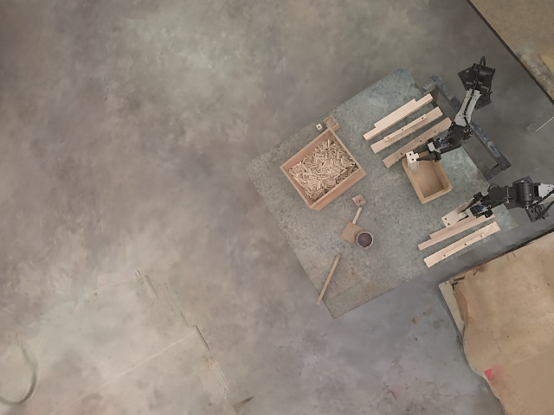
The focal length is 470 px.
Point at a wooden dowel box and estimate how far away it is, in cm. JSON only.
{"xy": [347, 185], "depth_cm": 238.4}
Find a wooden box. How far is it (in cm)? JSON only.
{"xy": [428, 177], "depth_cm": 235.9}
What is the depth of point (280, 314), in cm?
332.9
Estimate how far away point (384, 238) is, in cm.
241.4
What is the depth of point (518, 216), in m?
2.944
